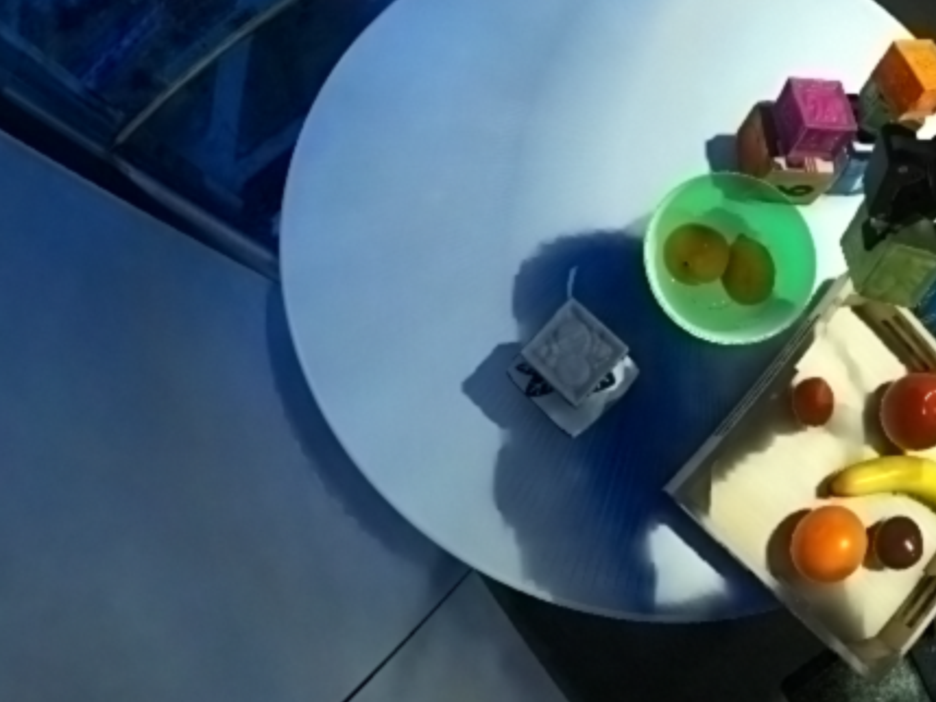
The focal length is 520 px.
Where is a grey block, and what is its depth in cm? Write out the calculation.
Location: (564, 365)
Edge pixels: (545, 383), (600, 322)
Span in the image = sqrt((600 - 545)^2 + (383 - 322)^2) = 82 px
Actual span ≈ 5.5 cm
Distance = focal length * actual span / span in the image = 520 * 5.5 / 82 = 34.9 cm
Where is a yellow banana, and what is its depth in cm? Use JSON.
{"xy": [928, 478], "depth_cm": 38.0}
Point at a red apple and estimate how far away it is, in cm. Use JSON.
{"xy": [930, 402], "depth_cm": 36.4}
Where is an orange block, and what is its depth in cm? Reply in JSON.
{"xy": [915, 75], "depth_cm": 29.9}
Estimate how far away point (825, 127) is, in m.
0.352
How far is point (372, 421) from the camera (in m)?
0.492
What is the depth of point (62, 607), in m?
0.312
